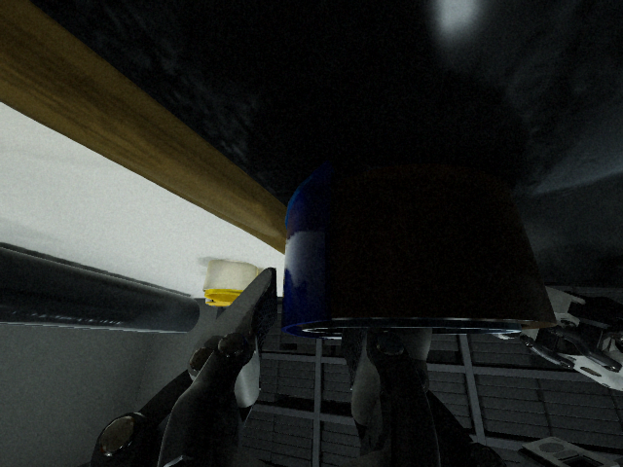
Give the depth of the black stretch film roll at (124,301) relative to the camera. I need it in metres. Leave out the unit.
0.522
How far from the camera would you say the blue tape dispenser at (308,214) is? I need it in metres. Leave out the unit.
0.092
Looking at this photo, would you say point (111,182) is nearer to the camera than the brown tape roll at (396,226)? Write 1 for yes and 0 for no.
0
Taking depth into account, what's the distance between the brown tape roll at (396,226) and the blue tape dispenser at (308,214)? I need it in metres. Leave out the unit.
0.032
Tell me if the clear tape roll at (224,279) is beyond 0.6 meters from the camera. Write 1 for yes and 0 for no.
0
